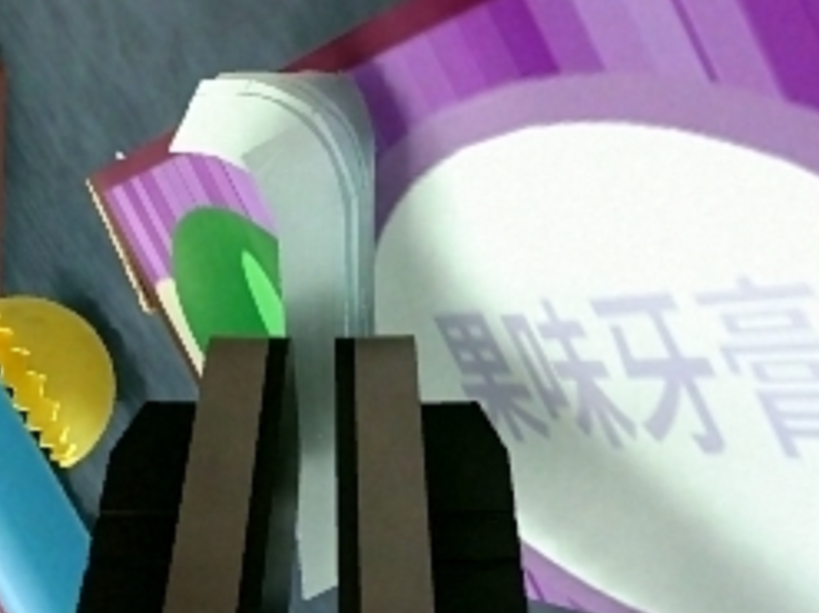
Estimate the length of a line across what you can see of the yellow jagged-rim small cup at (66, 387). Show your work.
Physical span ≈ 4.4 cm
Endpoints: (15, 298), (96, 440)
Span in pixels = √((96 − 15)² + (440 − 298)²) = 163 px
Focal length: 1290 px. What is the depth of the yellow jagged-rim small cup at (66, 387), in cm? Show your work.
Distance = focal length × physical span / span in pixels = 1290 × 4.4 / 163 = 34.8 cm
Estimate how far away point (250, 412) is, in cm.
10.0
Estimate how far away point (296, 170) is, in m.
0.099
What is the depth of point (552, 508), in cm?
11.2
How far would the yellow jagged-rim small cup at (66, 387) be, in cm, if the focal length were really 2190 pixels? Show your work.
Distance = focal length × physical span / span in pixels = 2190 × 4.4 / 163 = 59.1 cm
